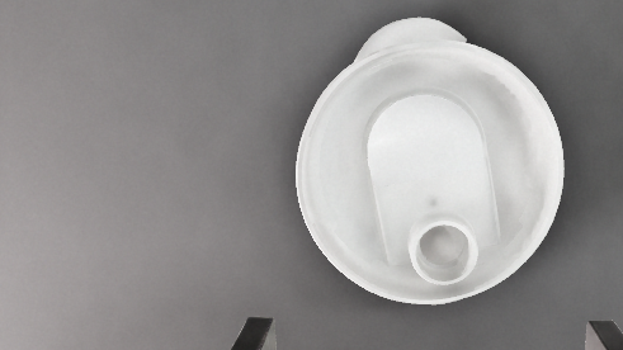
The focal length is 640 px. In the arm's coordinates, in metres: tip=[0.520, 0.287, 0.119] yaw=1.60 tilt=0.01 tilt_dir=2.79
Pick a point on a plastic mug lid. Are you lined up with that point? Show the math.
Plastic mug lid: pixel (439, 178)
Going straight down, the gripper lands at: (424, 293)
Offset right in the picture ≈ 0.005 m
Offset up in the picture ≈ 0.038 m
Picture right, in the arm's axes = (cos(yaw), sin(yaw)) = (cos(1.60), sin(1.60)) = (-0.029, 1.000)
Picture up, in the arm's axes = (-sin(yaw), cos(yaw)) = (-1.000, -0.029)
Move = offset right × picture right + offset up × picture up = 0.005 × (-0.029, 1.000) + 0.038 × (-1.000, -0.029) = (-0.038, 0.004) m
Target = tip + move = (0.520, 0.287) + (-0.038, 0.004) = (0.482, 0.291) m
Length of the move = √((-0.038)² + 0.004²) = 0.038 m
Lined up (within 0.02 m)? 0.038 ≥ 0.02, so no
